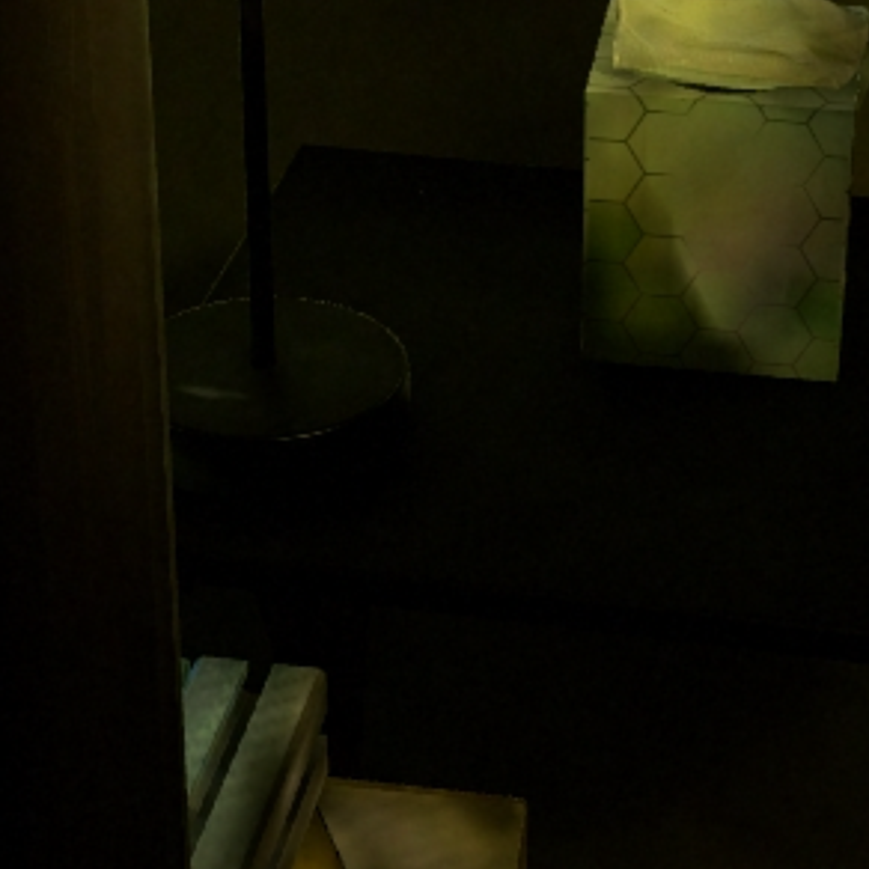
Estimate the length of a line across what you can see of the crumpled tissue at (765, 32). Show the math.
True span ≈ 10.7 cm
Opposite edges: (616, 24), (868, 39)
Span in the image = √((868 − 616)² + (39 − 24)²) = 252 px
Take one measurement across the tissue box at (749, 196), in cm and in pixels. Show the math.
True span ≈ 11.2 cm
Opposite edges: (583, 177), (850, 209)
Span in the image = √((850 − 583)² + (209 − 177)²) = 269 px
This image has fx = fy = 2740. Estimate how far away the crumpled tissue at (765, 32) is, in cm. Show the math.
Distance from the camera = focal length × true span ÷ span in the image = 2740 × 10.7 ÷ 252 = 116.3 cm
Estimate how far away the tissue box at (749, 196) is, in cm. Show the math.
Distance from the camera = focal length × true span ÷ span in the image = 2740 × 11.2 ÷ 269 = 114.1 cm
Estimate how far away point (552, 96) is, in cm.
146.5
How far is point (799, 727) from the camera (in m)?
1.627
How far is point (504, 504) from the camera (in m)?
1.082
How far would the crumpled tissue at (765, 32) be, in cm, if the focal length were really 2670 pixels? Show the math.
Distance from the camera = focal length × true span ÷ span in the image = 2670 × 10.7 ÷ 252 = 113.4 cm
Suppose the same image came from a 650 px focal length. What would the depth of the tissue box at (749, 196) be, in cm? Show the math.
Distance from the camera = focal length × true span ÷ span in the image = 650 × 11.2 ÷ 269 = 27.1 cm
